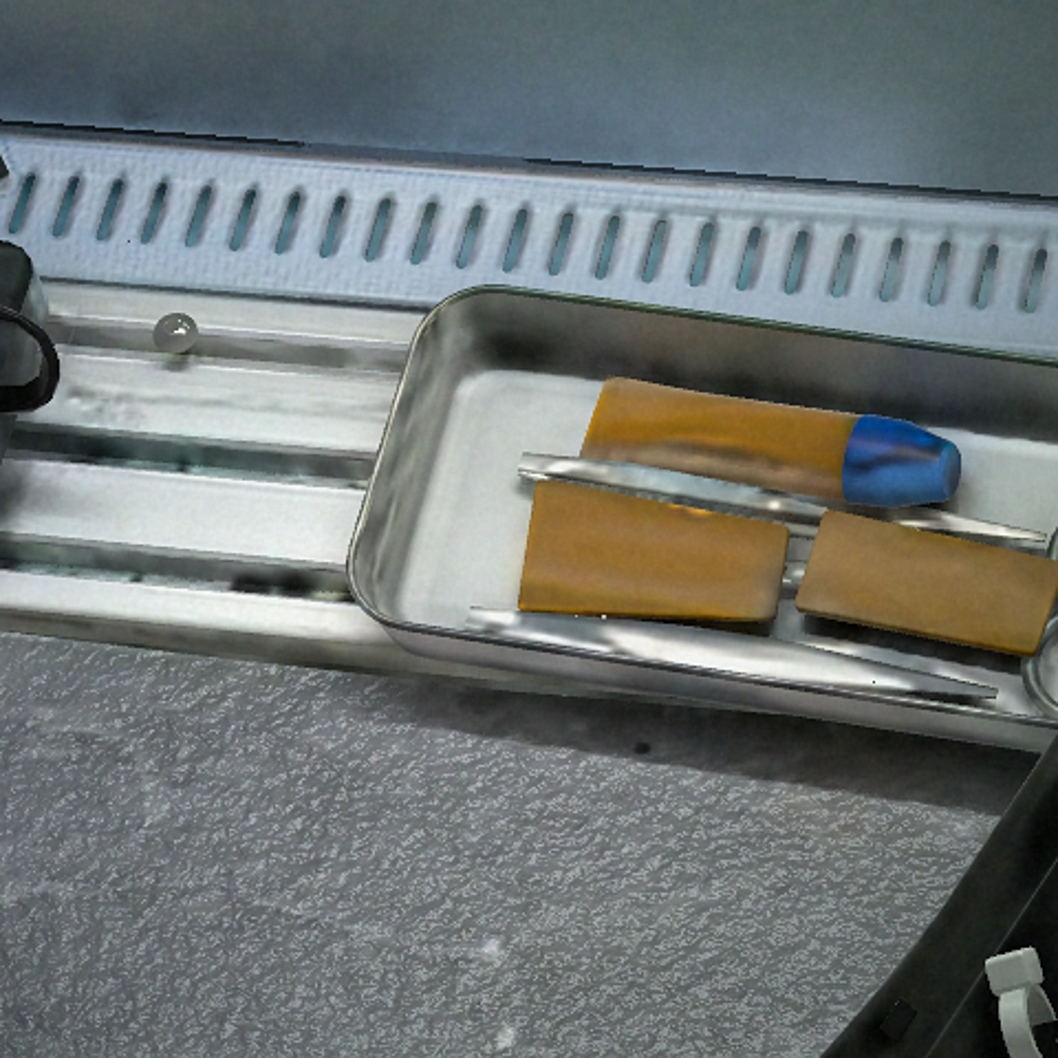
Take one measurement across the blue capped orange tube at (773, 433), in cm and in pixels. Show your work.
Real size ≈ 1.9 cm
Opposite edges: (766, 486), (778, 403)
Size in the image = √((778 - 766)² + (486 - 403)²) = 84 px
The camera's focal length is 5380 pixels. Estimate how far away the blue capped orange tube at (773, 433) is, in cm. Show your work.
Depth = focal length · real size / size in the image = 5380 · 1.9 / 84 = 121.7 cm
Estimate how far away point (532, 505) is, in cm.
118.4
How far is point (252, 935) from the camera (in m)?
1.152
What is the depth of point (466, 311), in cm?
119.6
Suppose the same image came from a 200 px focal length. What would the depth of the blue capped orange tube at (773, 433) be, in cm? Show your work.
Depth = focal length · real size / size in the image = 200 · 1.9 / 84 = 4.5 cm
